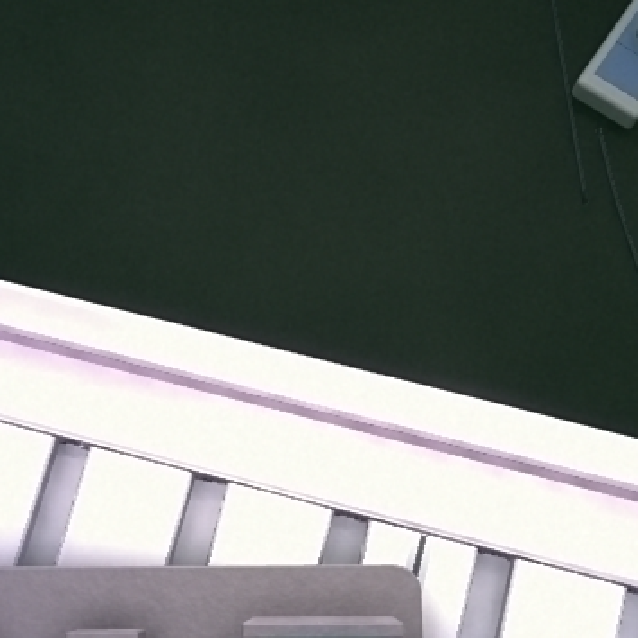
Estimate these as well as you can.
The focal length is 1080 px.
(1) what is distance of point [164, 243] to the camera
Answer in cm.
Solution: Roughly 115.3 centimetres.
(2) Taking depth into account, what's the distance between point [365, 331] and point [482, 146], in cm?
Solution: Roughly 24.0 centimetres.
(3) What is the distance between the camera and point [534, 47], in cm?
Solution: Roughly 119.5 centimetres.
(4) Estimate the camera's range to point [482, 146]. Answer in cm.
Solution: Roughly 117.2 centimetres.
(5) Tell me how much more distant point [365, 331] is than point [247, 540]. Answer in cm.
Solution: Roughly 83.6 centimetres.
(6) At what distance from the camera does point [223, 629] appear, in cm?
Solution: Roughly 28.4 centimetres.
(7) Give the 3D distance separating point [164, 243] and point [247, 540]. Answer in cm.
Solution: Roughly 88.3 centimetres.
